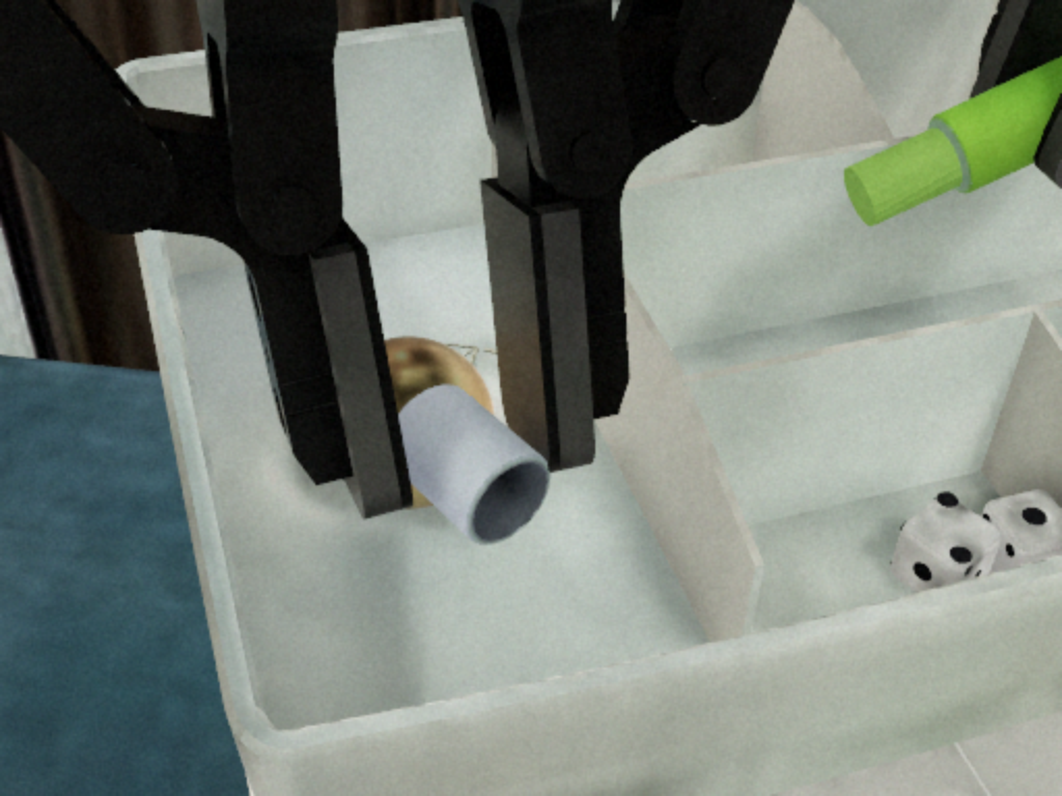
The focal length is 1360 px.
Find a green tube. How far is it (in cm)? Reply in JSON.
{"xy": [990, 129], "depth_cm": 22.8}
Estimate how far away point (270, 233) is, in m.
0.159
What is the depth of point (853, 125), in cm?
28.6
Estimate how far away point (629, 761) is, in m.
0.201
